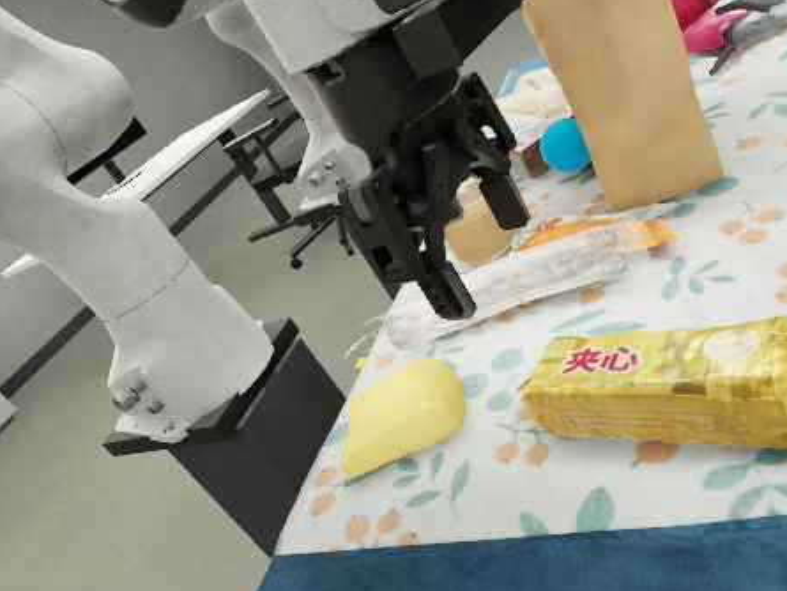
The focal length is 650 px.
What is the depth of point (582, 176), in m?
0.747
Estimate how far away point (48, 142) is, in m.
0.604
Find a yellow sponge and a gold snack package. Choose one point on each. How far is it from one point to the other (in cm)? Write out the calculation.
Yellow sponge: pixel (427, 404), depth ≈ 48.8 cm
Gold snack package: pixel (607, 381), depth ≈ 38.9 cm
Difference across the image ≈ 11.1 cm
Depth difference = 48.8 - 38.9 = 9.9 cm
Straight-line distance = √(difference across the image² + depth difference²) = √(11.1² + 9.9²) = 14.9 cm
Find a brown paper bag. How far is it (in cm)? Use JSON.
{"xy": [618, 25], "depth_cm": 55.8}
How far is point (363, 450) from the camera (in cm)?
49.6
